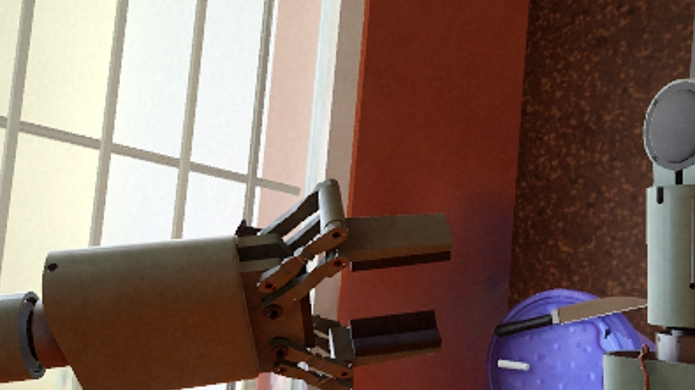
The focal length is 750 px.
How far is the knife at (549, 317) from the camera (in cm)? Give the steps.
Physical size ≈ 20.9 cm
Edges: (494, 329), (639, 298)
Size in pixels = sqrt((639 - 494)^2 + (329 - 298)^2) = 148 px
Depth = focal length * physical size / size in pixels = 750 * 20.9 / 148 = 105.9 cm
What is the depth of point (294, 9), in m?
1.159
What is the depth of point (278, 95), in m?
1.162
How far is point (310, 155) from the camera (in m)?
1.071
